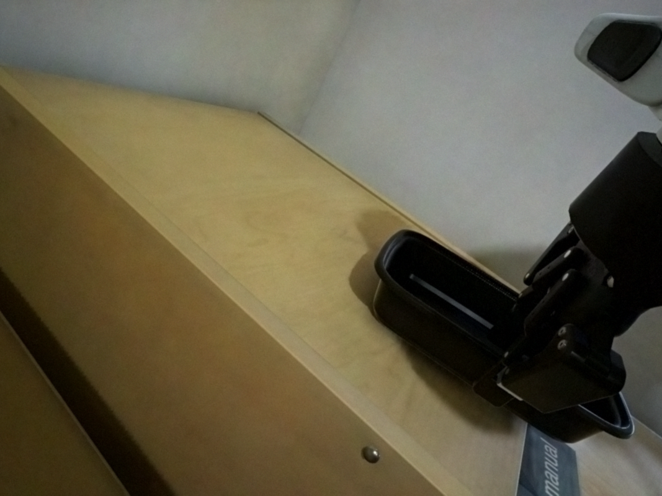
For this image, determine the depth of the point at column 281, row 56. In centimeters, please. Format: JSON
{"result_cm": 65.1}
For this image, determine the depth of the point at column 443, row 131. In centimeters, please. Format: JSON
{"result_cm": 65.9}
For this image, determine the depth of the point at column 159, row 252. In centimeters, please. Format: JSON
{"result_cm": 29.2}
For this image, determine the depth of the point at column 628, row 81. In centimeters, please. Format: JSON
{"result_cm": 17.5}
For this image, determine the depth of the point at column 165, row 284. In centimeters, please. Format: JSON
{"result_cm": 29.4}
For this image, determine the depth of the point at column 386, row 312. In centimeters, please. Format: JSON
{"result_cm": 31.4}
